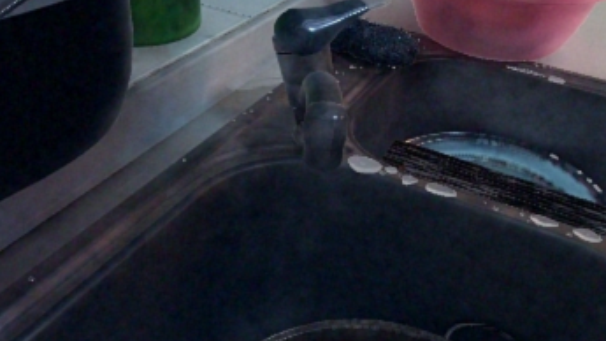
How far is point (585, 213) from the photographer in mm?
666

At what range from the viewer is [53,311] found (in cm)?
40.4

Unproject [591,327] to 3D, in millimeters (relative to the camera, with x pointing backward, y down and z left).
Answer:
(-501, 130, -238)

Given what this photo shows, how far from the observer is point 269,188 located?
0.573 metres

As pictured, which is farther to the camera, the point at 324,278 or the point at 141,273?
the point at 324,278

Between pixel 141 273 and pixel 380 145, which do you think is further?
pixel 380 145

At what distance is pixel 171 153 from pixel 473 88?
0.421m

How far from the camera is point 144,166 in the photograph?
0.539 m

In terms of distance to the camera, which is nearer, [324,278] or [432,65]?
[324,278]

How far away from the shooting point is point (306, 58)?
540mm

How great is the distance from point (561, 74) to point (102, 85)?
564mm

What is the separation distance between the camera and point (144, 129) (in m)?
0.558

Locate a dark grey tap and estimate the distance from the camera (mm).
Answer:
(318, 145), 347 mm

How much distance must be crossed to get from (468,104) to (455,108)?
0.017 meters

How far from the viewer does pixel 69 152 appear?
416mm

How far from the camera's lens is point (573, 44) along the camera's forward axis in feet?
2.751

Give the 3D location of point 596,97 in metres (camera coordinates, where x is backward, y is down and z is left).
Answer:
(-0.727, -0.087, -0.350)

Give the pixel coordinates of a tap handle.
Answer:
(311, 23)

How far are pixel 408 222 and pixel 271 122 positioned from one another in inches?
6.56
